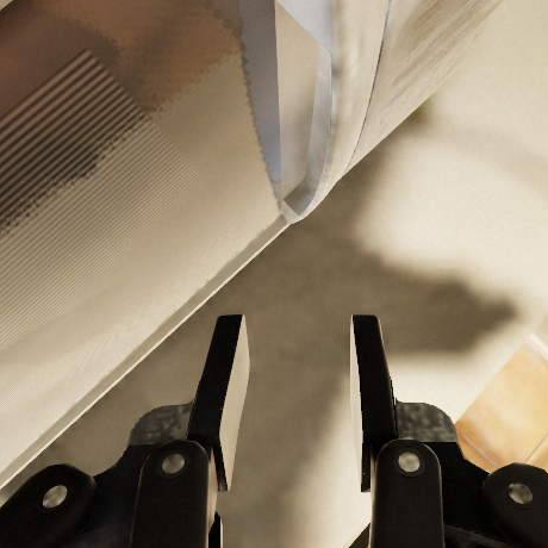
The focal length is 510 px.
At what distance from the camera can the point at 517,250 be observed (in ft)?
1.013

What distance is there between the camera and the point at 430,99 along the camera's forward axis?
318 millimetres

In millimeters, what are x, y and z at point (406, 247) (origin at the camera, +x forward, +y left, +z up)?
(316, -86, 19)

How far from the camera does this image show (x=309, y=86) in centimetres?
13.4

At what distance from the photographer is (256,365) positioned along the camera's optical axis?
0.322 metres

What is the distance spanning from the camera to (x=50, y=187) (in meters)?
0.090

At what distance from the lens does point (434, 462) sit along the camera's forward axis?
9.5cm

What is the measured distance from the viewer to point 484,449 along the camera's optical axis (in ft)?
3.905

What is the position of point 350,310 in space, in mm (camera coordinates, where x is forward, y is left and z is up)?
(318, -50, -20)

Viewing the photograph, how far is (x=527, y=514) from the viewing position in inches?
3.40

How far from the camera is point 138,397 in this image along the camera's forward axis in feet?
1.077

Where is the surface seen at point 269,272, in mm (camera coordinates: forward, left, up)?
(324, 0, 4)
